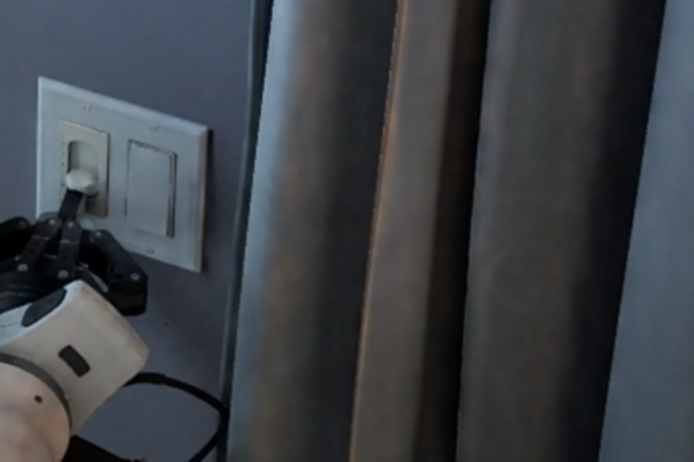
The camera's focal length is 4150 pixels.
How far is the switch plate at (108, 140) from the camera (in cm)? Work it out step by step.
Real size: about 11.5 cm
Edge pixels: (37, 149), (205, 200)
Size in pixels = sqrt((205 - 37)^2 + (200 - 149)^2) = 176 px
Depth = focal length * real size / size in pixels = 4150 * 11.5 / 176 = 271.2 cm
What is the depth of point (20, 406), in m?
2.39
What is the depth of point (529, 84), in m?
2.30
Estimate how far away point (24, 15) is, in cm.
257.6
